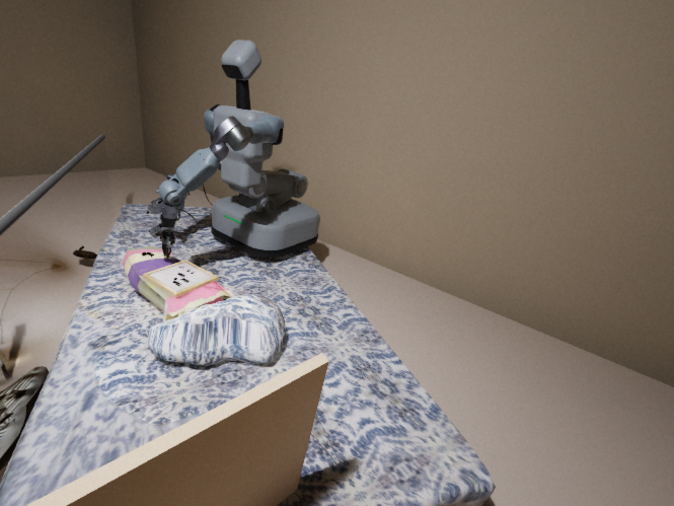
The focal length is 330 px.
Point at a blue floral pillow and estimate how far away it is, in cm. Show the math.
Location: (254, 320)
Edge pixels: (145, 333), (285, 327)
Apparent size = sqrt((285 - 145)^2 + (333 - 327)^2) = 140 px
Actual size: about 51.5 cm
Distance from the camera = focal length * actual size / apparent size = 330 * 51.5 / 140 = 121.4 cm
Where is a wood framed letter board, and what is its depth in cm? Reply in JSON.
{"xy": [197, 280], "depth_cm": 144.8}
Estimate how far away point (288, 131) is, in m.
2.799
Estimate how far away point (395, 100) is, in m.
2.202
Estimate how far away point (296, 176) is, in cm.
210.9
